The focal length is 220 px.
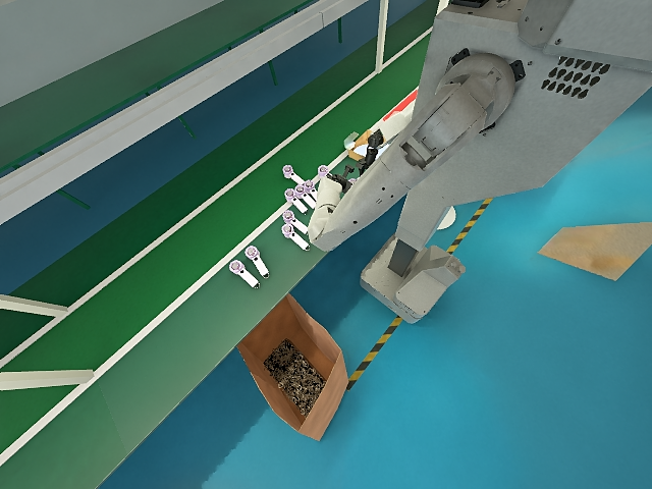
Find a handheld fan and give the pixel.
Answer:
[235, 266]

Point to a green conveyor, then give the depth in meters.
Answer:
[119,314], 1.183 meters

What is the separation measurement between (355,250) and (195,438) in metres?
1.768

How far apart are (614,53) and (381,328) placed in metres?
1.637

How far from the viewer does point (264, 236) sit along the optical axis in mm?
1311

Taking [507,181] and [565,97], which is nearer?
[565,97]

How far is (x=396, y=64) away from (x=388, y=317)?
7.233ft

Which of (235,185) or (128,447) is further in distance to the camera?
(235,185)

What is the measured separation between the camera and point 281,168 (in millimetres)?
1557

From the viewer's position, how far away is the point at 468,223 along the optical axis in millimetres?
2010

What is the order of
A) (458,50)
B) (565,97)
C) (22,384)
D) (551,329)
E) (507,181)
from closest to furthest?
1. (565,97)
2. (458,50)
3. (507,181)
4. (22,384)
5. (551,329)

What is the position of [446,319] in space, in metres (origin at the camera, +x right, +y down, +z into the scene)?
(0.901, 0.559, 1.666)

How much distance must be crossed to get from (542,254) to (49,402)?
317.8cm

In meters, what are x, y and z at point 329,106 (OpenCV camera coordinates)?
(0.029, -1.129, 1.826)

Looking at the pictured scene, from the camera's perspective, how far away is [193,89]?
52.7 centimetres

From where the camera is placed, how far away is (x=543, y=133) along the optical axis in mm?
482

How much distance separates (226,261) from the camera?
1.258m

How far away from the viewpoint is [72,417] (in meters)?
0.983

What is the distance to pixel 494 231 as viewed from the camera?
1.946m
